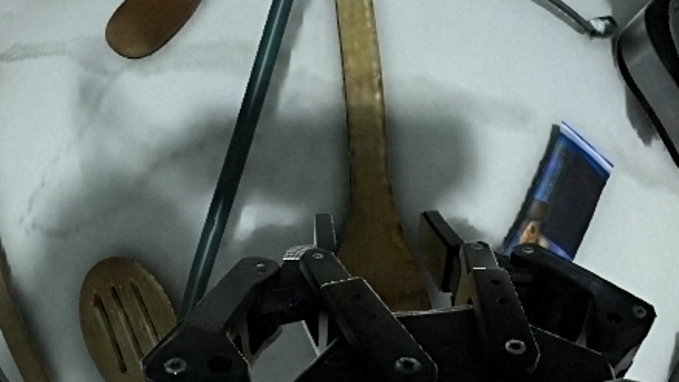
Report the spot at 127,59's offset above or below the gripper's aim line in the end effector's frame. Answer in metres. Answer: 0.081 up
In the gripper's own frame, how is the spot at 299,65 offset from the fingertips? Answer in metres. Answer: 0.035 left, 0.073 up and 0.072 forward
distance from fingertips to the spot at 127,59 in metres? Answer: 0.191
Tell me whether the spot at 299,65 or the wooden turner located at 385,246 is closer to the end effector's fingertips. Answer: wooden turner located at 385,246
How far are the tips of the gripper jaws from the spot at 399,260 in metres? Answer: 0.027
